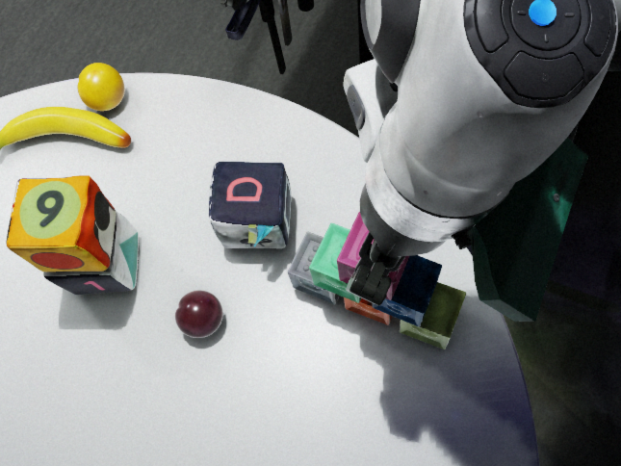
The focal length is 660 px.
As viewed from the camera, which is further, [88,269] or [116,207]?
[116,207]

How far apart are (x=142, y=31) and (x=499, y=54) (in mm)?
1790

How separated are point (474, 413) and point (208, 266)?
34.7 cm

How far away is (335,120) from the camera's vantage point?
5.634ft

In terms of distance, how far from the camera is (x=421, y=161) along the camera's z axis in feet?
1.127

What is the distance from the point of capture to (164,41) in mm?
1878

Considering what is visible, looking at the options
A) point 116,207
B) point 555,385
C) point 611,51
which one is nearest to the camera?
point 611,51

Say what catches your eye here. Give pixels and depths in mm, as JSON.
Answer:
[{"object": "yellow fruit", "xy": [96, 80], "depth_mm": 848}, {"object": "dark red plum", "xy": [206, 317], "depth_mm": 720}, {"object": "yellow banana", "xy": [12, 129], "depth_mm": 857}, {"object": "orange toy cube", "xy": [54, 209], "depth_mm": 656}]

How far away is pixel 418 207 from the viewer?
1.270ft

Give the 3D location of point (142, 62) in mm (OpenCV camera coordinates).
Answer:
(-469, -477, 1857)

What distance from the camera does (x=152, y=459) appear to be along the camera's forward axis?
0.704 metres

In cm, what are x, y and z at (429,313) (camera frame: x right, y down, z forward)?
(12.5, 8.4, 68.5)

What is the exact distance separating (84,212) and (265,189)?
0.630 feet

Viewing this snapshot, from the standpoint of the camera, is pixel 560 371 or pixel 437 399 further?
pixel 560 371

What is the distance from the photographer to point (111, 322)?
0.771 metres

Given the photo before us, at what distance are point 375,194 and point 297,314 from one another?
0.359m

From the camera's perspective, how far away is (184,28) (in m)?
1.890

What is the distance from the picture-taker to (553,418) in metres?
1.372
